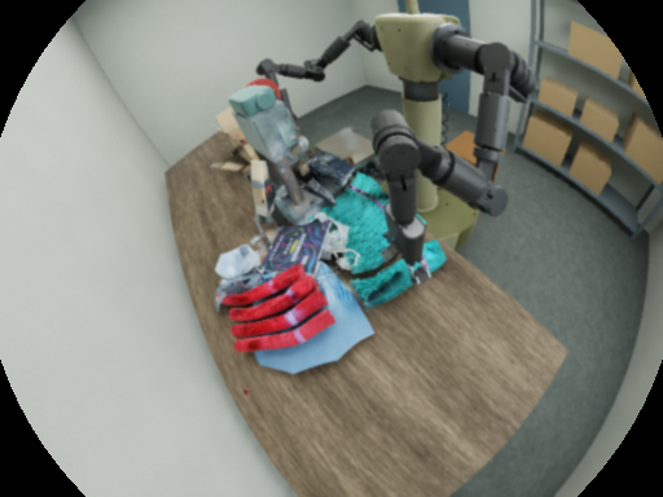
Between the teal grey press machine at (267, 113) and the white plastic bag at (339, 237), the one closer to the camera is the teal grey press machine.
The spot at (549, 275) sits 43.2 inches from the camera.
Between the spot at (447, 410) and the spot at (429, 337), the nearer to the camera turns out to be the spot at (447, 410).
Seen from the camera, the spot at (78, 272) lies at a depth of 13.7 inches.
Relative to the spot at (517, 260), the spot at (180, 168) is further back by 10.7 inches.
